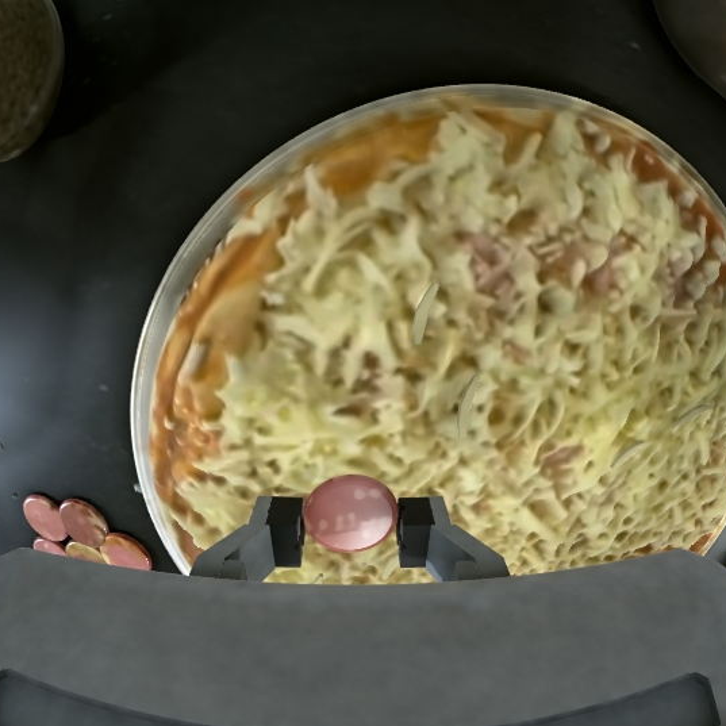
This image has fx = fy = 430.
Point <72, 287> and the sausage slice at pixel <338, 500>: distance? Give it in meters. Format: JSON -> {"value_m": 0.148}
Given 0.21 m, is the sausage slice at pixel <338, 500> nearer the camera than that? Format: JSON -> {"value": true}
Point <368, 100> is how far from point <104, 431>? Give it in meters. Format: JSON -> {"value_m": 0.188}
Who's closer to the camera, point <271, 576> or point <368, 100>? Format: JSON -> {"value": "point <368, 100>"}
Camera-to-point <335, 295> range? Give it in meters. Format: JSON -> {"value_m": 0.145}
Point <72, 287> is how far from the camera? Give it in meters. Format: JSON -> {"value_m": 0.162}
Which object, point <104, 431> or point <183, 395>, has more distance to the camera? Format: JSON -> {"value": "point <104, 431>"}
